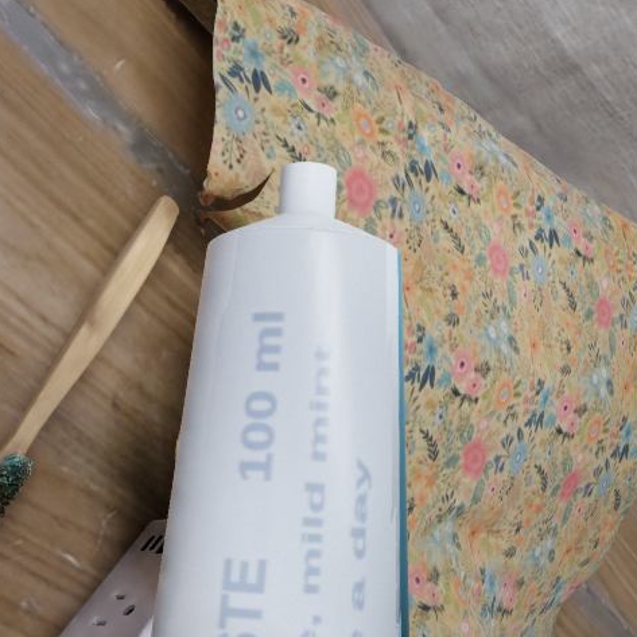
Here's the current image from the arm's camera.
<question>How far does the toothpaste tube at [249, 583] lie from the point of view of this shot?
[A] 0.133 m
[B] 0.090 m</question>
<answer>[A]</answer>
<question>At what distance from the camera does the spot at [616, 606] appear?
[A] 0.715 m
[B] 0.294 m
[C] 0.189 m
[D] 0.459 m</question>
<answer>[A]</answer>
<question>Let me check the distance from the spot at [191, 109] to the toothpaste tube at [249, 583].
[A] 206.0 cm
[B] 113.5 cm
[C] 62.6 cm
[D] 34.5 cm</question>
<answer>[D]</answer>
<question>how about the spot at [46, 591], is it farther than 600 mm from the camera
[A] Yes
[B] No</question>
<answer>[B]</answer>
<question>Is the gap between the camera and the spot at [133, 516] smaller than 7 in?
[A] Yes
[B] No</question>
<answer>[B]</answer>
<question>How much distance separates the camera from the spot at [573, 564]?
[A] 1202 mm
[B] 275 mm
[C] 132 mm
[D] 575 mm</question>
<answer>[D]</answer>
